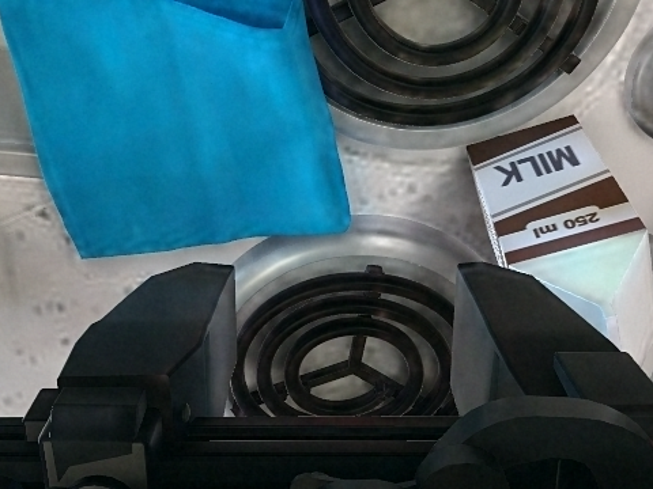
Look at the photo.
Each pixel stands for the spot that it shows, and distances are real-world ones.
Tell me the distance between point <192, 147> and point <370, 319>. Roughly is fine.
4 in
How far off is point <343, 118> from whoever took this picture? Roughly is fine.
I'd say 11 in.
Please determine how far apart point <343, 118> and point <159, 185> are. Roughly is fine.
3 in
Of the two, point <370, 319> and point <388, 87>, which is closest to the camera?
Point <388, 87>, it seems.
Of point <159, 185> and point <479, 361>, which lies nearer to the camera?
Point <479, 361> is in front.
